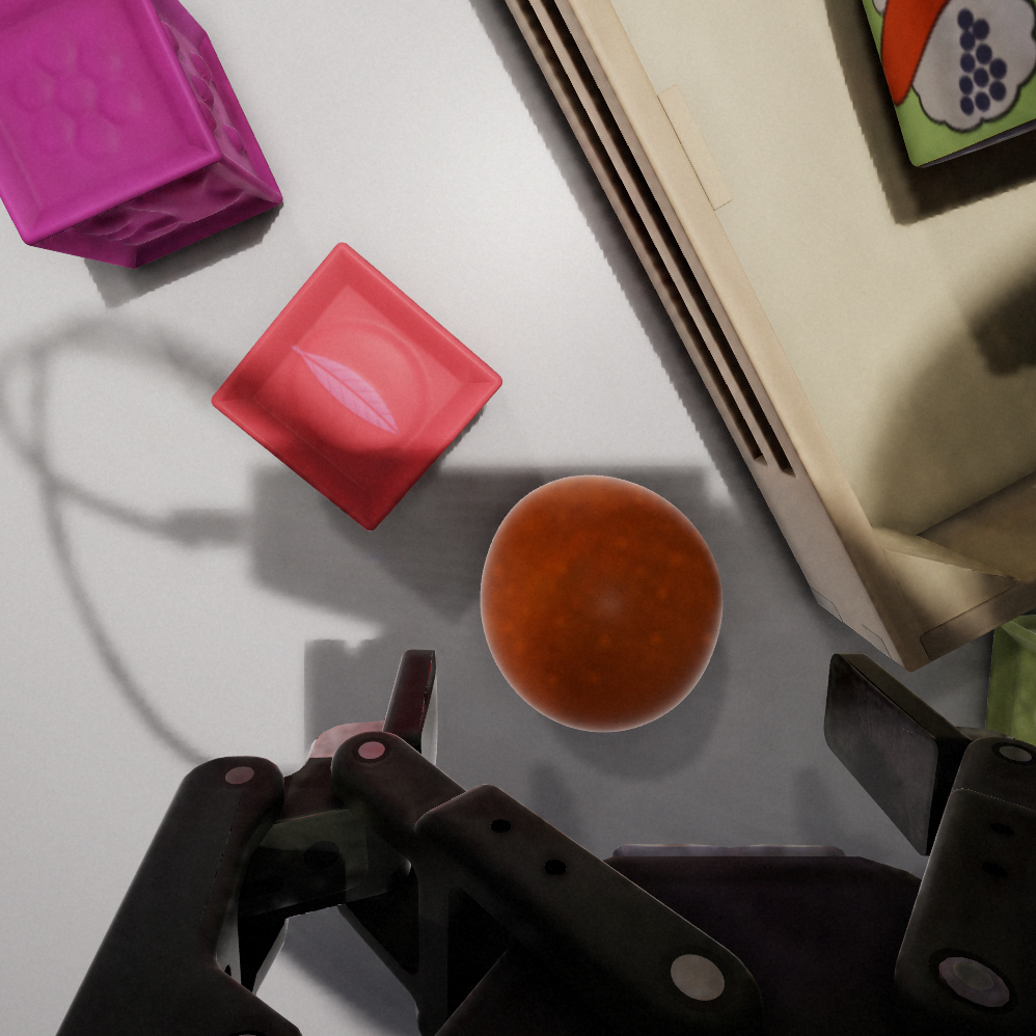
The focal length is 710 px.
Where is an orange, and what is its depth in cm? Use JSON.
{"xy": [644, 606], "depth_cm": 17.7}
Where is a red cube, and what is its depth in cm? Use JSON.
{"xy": [331, 358], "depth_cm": 18.2}
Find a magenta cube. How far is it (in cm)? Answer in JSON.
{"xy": [133, 168], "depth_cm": 17.4}
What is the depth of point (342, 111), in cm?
22.1
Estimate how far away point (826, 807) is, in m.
0.264
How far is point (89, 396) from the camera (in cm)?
23.5
